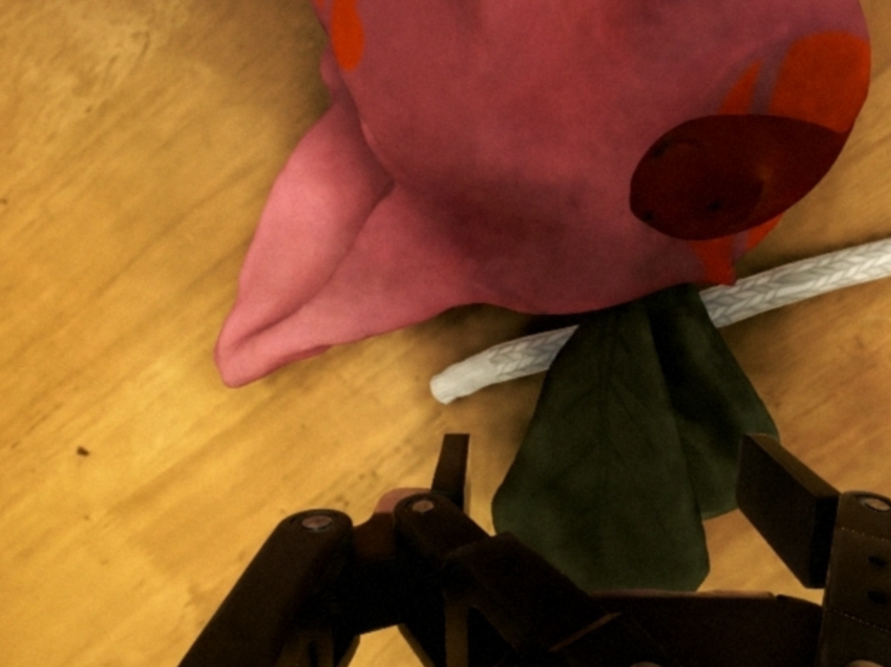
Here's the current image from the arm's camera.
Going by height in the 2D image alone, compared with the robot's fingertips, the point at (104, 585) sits lower.
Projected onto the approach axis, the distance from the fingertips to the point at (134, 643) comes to 2.0 inches.
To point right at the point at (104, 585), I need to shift 7.5 inches left and 3.2 inches down.
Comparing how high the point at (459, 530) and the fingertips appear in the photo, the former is lower.
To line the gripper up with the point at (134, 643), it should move 7.1 inches left and 4.2 inches down.
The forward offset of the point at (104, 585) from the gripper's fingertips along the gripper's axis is 2.1 inches.
